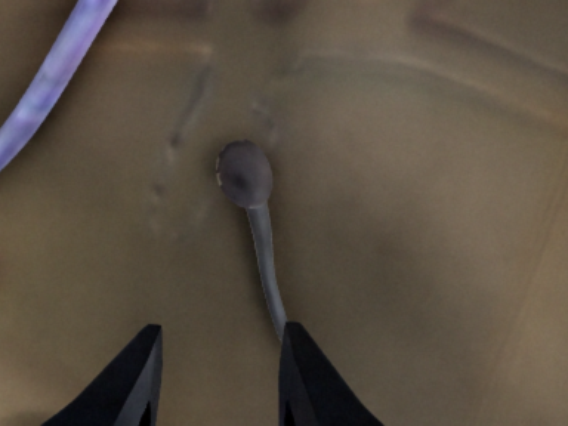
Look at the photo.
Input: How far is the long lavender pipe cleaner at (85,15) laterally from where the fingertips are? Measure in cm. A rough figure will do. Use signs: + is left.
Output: 3
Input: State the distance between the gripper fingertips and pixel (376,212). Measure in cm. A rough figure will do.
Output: 5
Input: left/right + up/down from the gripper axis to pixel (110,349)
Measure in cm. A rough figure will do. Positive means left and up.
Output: [3, -3]
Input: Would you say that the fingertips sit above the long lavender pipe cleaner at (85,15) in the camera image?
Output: no
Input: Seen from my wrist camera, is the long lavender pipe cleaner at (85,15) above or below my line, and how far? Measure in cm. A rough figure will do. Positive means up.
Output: 6
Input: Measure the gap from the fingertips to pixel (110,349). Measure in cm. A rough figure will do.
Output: 6
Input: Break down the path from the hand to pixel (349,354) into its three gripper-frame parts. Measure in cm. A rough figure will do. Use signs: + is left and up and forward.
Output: [-3, -3, 3]
